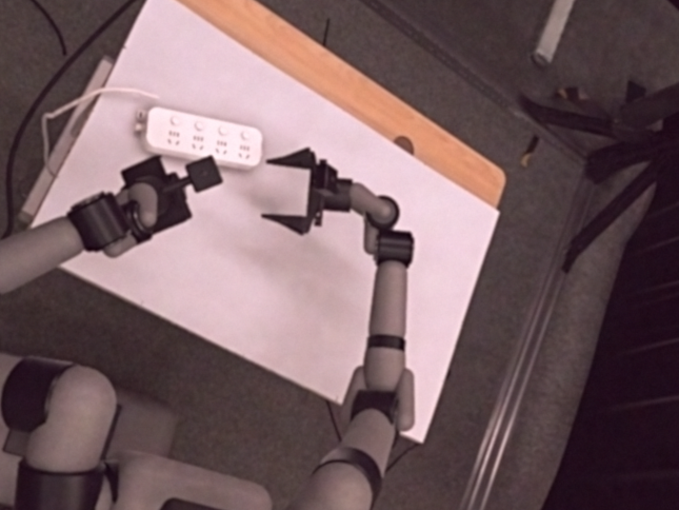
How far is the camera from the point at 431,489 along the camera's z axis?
95.03 inches

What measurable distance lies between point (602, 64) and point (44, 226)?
234.5 cm

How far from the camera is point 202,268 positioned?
1.479 metres

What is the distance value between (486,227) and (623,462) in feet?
3.319

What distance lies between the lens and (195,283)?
146.9 centimetres

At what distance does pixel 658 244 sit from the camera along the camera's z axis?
8.946 ft

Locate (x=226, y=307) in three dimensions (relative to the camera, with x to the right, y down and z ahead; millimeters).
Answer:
(-192, 89, 1492)

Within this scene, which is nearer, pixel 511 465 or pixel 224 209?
pixel 224 209

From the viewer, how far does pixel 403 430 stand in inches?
52.18

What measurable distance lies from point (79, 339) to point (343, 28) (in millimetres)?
1126

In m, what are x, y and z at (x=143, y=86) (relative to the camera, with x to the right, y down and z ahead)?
(-0.326, -0.279, 1.468)

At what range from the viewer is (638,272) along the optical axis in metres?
2.745

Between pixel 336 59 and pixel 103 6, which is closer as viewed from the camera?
pixel 336 59

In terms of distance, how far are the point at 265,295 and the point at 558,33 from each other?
172.8 cm

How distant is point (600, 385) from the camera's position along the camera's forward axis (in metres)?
2.660

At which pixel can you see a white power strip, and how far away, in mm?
(183,138), 1460 mm

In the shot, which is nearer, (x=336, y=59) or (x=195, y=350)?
(x=336, y=59)

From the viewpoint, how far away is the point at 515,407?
252.3 cm
